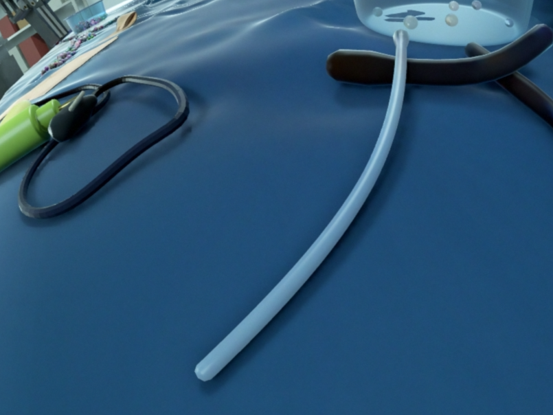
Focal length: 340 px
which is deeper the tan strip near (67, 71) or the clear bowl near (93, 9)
The farther one is the clear bowl.
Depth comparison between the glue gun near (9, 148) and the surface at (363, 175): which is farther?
The glue gun near (9, 148) is further.
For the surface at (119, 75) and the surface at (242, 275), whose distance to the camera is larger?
The surface at (119, 75) is deeper.
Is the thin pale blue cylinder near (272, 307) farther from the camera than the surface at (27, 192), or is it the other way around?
That's the surface at (27, 192).
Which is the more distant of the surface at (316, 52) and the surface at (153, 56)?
Looks like the surface at (153, 56).
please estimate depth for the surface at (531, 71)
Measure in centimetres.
About 12.8 centimeters from the camera.
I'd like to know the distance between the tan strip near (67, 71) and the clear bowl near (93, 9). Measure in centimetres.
Just about 61.6 centimeters.
